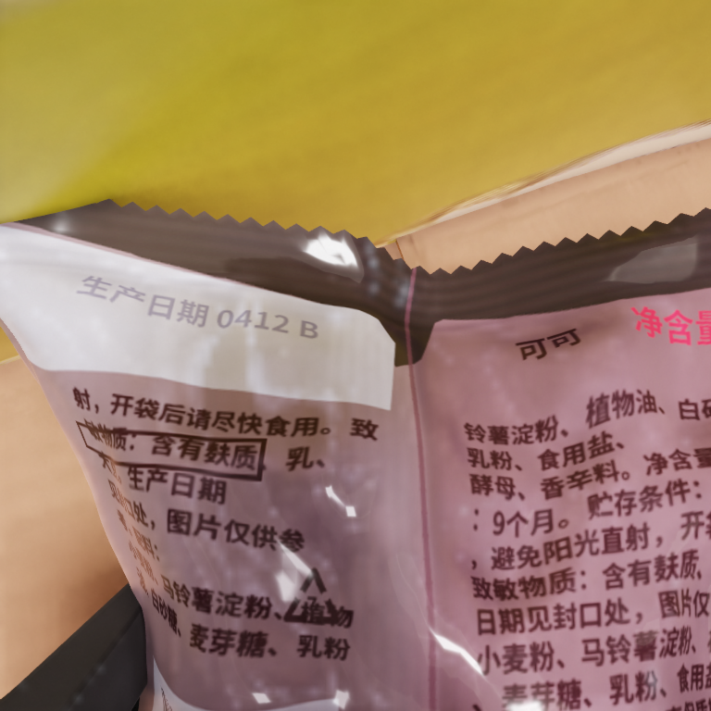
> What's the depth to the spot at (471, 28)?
It's 8.7cm away.
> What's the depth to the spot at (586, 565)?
It's 7.8cm away.
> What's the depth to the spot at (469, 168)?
It's 14.2cm away.
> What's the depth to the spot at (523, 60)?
It's 10.2cm away.
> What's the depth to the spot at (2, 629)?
It's 17.2cm away.
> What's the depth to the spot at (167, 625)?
It's 8.1cm away.
